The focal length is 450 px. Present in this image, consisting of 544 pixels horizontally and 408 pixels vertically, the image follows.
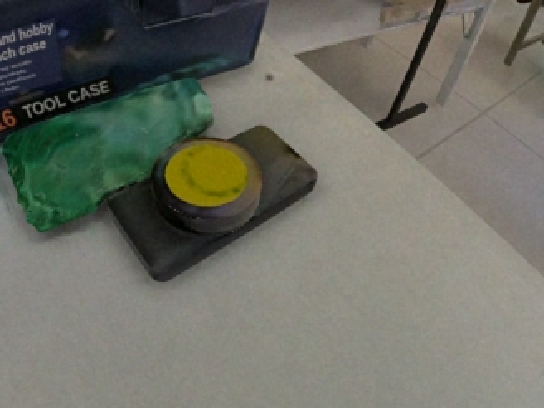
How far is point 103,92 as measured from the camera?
1.024ft

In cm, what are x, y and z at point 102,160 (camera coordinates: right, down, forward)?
(-10.6, -2.5, 26.7)

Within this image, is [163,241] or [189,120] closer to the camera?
[163,241]

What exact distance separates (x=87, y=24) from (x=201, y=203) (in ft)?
0.47

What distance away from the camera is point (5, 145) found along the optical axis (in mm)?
276

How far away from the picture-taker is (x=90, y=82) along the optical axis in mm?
297

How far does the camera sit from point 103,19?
0.875 feet

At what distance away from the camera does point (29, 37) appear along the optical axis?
0.24 m

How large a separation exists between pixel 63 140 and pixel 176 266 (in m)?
0.11

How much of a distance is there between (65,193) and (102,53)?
0.346ft

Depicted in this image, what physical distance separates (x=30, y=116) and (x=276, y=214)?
187mm

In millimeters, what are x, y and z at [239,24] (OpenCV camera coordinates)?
(-27, -145, 345)

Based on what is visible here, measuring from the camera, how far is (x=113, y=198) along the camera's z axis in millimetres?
264

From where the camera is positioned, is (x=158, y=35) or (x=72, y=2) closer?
(x=72, y=2)

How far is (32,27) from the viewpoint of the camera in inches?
9.24

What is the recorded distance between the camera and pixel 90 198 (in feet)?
0.85
